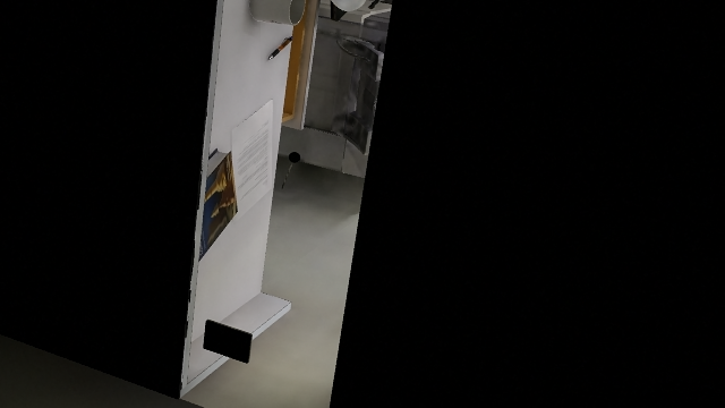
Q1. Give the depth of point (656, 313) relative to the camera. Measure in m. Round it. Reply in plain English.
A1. Point (656, 313) sits 1.7 m from the camera.

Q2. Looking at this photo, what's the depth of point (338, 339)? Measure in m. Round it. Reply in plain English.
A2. By my estimate, point (338, 339) is 2.6 m from the camera.

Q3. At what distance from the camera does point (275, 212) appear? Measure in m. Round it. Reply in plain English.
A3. The z-distance from the camera to point (275, 212) is 3.5 m.

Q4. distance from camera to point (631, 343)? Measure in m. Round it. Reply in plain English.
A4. The estimated depth of point (631, 343) from the camera is 1.8 m.

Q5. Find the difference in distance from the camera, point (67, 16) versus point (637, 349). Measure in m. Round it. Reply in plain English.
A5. The range offset of point (67, 16) beyond point (637, 349) is 0.3 m.

